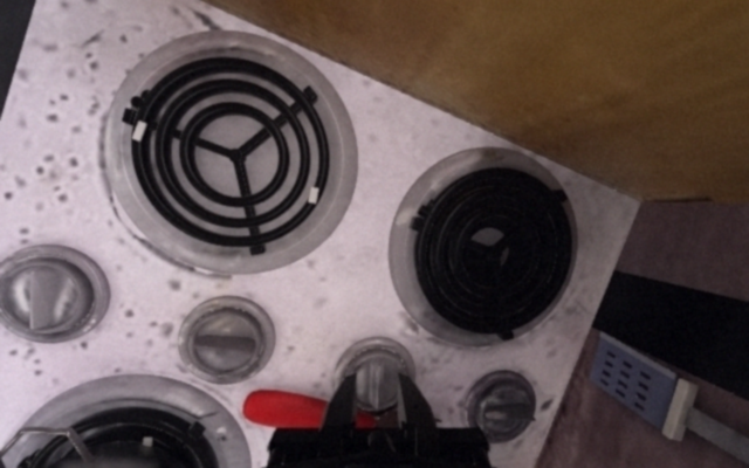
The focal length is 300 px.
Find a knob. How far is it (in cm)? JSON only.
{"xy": [75, 293], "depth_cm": 16.2}
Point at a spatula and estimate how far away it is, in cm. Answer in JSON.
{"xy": [664, 399], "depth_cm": 16.1}
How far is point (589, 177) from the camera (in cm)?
21.1
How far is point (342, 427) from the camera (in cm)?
13.5
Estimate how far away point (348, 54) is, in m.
0.163
